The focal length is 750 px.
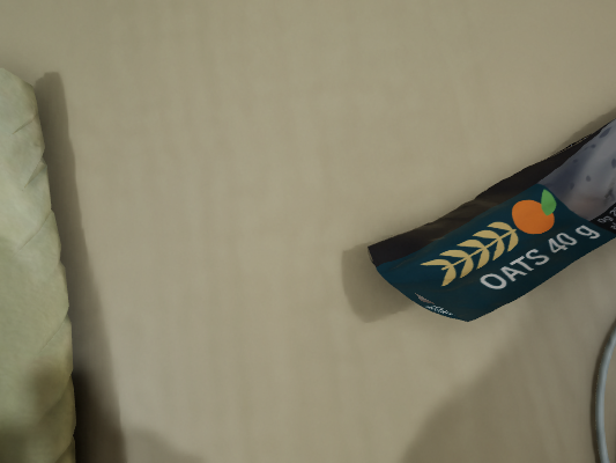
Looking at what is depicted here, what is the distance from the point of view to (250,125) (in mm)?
258

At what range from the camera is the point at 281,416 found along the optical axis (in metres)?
0.244

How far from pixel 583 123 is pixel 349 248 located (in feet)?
0.296

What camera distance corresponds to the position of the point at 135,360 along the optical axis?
9.79 inches

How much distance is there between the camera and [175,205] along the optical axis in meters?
0.255

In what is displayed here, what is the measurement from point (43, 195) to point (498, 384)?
0.526 ft

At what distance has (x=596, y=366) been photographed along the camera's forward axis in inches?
9.56

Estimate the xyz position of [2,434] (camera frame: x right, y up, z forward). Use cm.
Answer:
(-8.9, -5.9, 22.0)

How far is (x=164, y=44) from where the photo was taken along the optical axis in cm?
26.3

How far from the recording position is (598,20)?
258 millimetres

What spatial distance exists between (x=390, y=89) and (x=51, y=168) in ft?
0.392

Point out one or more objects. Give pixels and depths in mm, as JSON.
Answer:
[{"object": "snack bar", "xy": [606, 205], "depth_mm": 231}]

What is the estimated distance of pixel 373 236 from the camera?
0.251 m

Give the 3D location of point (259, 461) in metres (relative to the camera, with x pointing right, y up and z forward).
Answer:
(-0.016, -0.074, 0.243)

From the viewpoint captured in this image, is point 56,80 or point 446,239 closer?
point 446,239

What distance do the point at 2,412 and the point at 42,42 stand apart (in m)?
0.127

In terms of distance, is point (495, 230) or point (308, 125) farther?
point (308, 125)
